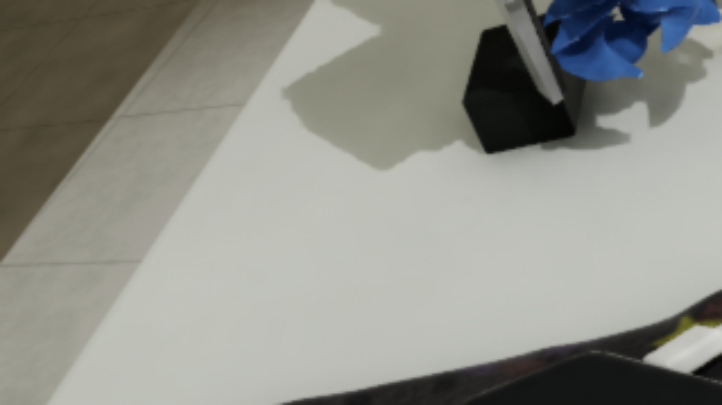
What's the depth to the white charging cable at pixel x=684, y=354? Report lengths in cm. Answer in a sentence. The white charging cable at pixel x=684, y=354 has a depth from the camera of 36.1 cm.
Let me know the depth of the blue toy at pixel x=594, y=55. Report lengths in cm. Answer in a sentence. The blue toy at pixel x=594, y=55 has a depth from the camera of 48.2 cm.
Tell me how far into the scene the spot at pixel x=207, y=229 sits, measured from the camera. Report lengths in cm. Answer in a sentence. Seen from the camera, the spot at pixel x=207, y=229 lies at a depth of 58.7 cm.
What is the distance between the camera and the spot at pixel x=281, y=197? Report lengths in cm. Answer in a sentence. The z-distance from the camera to the spot at pixel x=281, y=197 is 58.2 cm.
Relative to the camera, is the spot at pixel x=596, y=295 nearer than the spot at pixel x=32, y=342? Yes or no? yes
